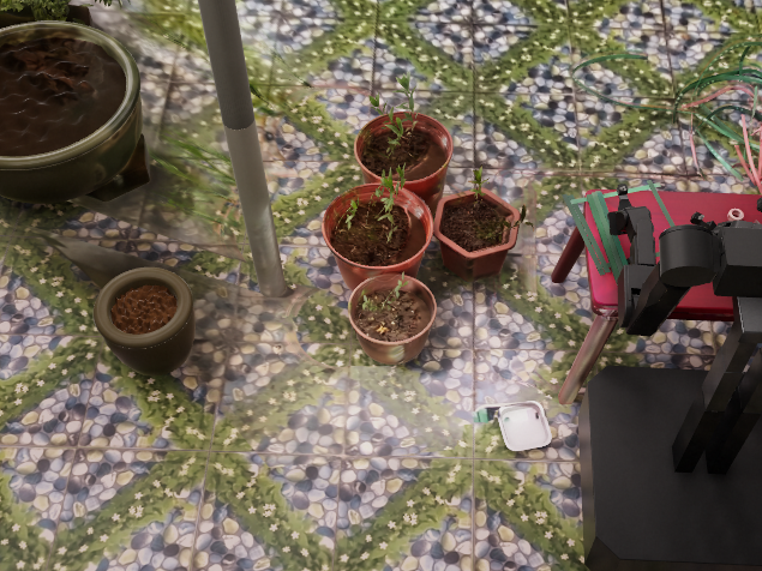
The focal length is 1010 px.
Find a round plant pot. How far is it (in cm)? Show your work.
Location: (403, 300)
Edge pixels: (378, 279), (413, 358)
Size in the image = √((413 - 378)² + (358 - 279)²) = 86 px
Physical size ≈ 27.9 cm
Distance from the camera = focal length × physical size / size in the image = 1010 × 27.9 / 86 = 327.7 cm
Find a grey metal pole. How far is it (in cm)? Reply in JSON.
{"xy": [267, 262], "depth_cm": 326.8}
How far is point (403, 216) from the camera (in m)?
3.41
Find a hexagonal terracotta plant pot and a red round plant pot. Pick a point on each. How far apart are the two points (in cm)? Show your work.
Hexagonal terracotta plant pot: at (480, 217), depth ≈ 345.5 cm
Red round plant pot: at (357, 223), depth ≈ 337.6 cm
Gap across the image ≈ 41.4 cm
Depth gap = 345.5 - 337.6 = 7.9 cm
Total distance = √(gap across the image² + depth gap²) = √(41.4² + 7.9²) = 42.1 cm
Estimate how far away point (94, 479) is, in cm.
303.3
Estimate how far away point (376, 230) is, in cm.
337.0
